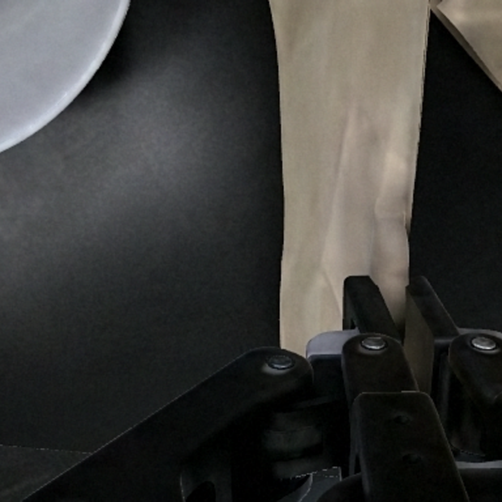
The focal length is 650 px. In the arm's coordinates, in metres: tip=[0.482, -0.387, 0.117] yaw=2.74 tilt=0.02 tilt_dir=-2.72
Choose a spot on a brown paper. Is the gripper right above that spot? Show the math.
Brown paper: pixel (454, 33)
Where the gripper would land: (331, 194)
Gap right in the image ≈ 0.049 m
Gap up in the image ≈ 0.067 m
Image right, in the arm's axes = (cos(yaw), sin(yaw)) = (cos(2.74), sin(2.74)) = (-0.920, 0.391)
Image up, in the arm's axes = (-sin(yaw), cos(yaw)) = (-0.391, -0.920)
Move = gap right × image right + gap up × image up = 0.049 × (-0.920, 0.391) + 0.067 × (-0.391, -0.920) = (-0.071, -0.042) m
Goal = tip + move = (0.482, -0.387) + (-0.071, -0.042) = (0.411, -0.429) m
Distance to move = √((-0.071)² + (-0.042)²) = 0.082 m
Lined up (within 0.02 m)? 0.082 ≥ 0.02, so no
